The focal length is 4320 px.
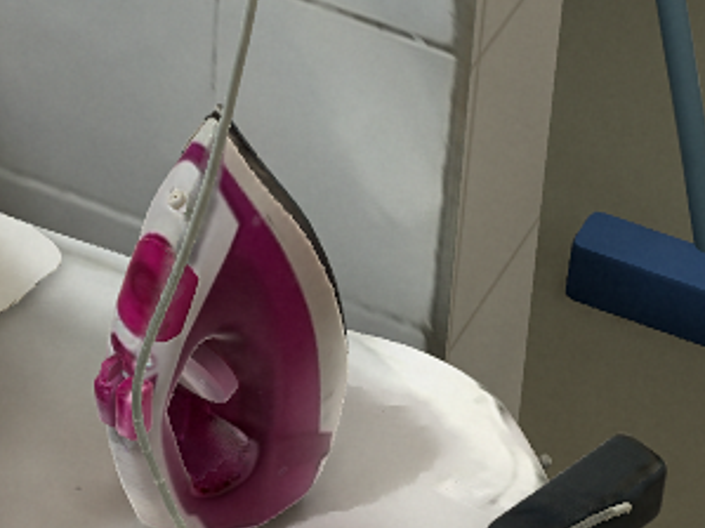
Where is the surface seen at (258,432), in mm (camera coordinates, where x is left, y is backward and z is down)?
(51, -2352, 92)

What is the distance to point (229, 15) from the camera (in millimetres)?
2523

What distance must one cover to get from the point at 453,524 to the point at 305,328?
183mm

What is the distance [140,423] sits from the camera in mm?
2090

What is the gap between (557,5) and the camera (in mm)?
2596

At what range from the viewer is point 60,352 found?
8.224 feet

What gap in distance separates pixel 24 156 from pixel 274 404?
15.96 inches

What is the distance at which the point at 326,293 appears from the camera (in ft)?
7.56

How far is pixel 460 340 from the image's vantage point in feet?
8.65

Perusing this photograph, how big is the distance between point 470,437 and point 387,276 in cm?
15.5

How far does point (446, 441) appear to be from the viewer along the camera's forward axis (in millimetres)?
2474

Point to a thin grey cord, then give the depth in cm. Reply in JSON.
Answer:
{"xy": [156, 319], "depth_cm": 198.8}

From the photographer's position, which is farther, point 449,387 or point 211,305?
point 449,387

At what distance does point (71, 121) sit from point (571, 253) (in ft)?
4.35

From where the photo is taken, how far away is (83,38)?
2.59 meters

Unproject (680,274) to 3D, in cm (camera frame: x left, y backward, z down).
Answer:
(-29.4, -387.6, 1.0)

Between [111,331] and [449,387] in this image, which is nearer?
[111,331]
